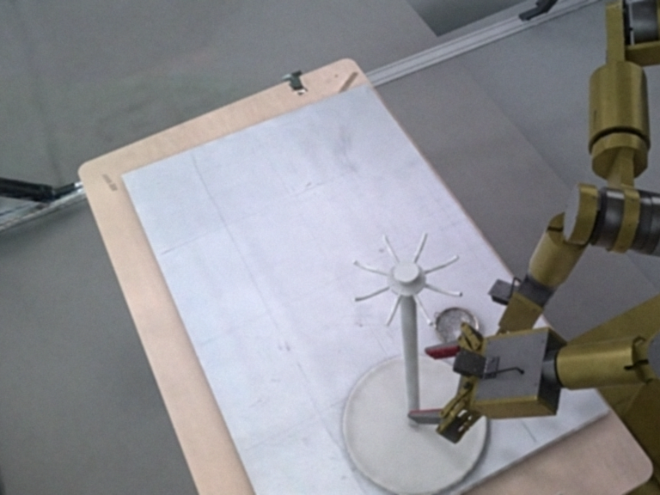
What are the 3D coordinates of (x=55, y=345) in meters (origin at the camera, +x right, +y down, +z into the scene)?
(-0.709, 0.253, 1.969)

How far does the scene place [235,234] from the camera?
1319mm

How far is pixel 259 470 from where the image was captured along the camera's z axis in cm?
108.1

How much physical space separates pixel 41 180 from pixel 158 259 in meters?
1.158

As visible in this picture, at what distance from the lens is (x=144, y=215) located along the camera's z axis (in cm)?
136.5

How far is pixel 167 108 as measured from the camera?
2.404m

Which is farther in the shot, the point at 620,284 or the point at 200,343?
the point at 620,284

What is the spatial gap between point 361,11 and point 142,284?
5.232ft

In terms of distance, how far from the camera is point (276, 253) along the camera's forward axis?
4.223 feet

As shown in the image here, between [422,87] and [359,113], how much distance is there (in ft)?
3.125

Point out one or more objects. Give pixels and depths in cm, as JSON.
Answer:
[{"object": "small mesh strainer", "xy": [470, 314], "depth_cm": 116.1}, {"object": "white stand", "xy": [389, 455], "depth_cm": 106.1}]

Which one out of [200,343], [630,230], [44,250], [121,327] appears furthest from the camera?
[44,250]

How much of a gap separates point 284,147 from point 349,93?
7.16 inches

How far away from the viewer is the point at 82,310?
201.8 centimetres

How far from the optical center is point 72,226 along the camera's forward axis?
7.153ft

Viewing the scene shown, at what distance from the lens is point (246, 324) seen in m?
1.217

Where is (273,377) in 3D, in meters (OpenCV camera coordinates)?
(-0.087, 0.202, 1.159)

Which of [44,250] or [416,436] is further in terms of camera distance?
[44,250]
